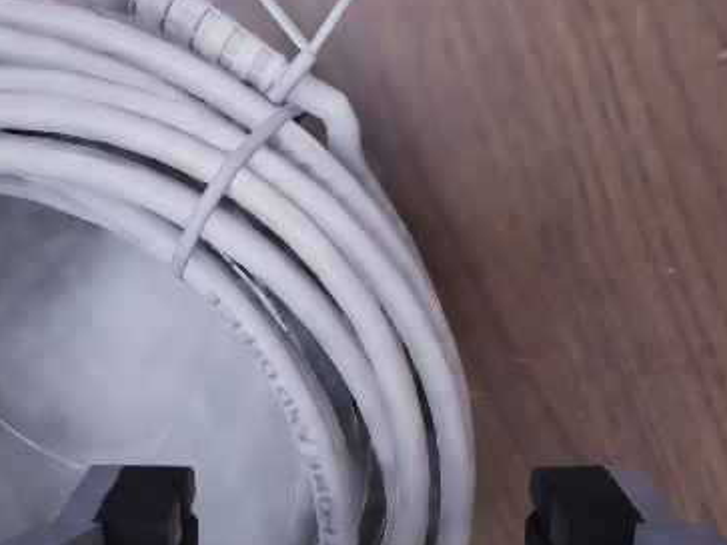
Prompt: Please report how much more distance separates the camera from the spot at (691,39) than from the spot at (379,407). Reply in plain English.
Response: Depth difference is 7.6 cm.

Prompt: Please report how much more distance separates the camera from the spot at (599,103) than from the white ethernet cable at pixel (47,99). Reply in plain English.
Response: Depth difference is 9.2 cm.

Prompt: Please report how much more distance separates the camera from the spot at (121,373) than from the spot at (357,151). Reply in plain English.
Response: Depth difference is 7.1 cm.

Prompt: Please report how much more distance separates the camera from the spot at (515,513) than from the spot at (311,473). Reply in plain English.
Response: Depth difference is 10.9 cm.

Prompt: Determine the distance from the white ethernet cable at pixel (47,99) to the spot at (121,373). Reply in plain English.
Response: approx 10.8 cm

